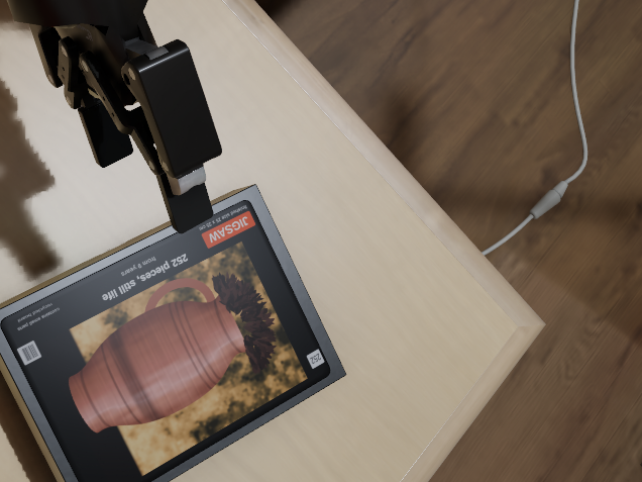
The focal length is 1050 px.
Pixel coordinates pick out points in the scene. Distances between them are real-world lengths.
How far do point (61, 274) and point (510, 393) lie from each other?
3.918 ft

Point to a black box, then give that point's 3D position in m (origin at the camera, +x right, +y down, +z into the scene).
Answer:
(191, 317), at (-0.083, 0.049, 0.678)

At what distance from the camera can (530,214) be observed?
1770 millimetres

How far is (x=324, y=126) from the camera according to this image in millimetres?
780

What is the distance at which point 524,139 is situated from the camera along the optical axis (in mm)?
1790

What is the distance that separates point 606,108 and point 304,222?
4.045 ft

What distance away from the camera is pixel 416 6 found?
5.637 feet

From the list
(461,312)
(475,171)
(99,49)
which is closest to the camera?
(99,49)

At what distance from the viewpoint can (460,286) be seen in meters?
0.82

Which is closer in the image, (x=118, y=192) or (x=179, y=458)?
(x=179, y=458)

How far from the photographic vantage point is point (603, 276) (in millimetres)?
1841

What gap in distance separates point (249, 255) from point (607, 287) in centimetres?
127.4

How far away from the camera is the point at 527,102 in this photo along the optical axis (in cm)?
179.7

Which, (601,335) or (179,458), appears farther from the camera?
(601,335)

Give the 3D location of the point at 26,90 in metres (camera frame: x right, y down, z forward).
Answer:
(-0.194, -0.099, 0.694)

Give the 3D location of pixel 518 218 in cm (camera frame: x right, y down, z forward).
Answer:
(33.4, -3.8, 177.6)

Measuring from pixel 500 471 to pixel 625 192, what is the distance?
0.55 metres

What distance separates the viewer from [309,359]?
70.9cm
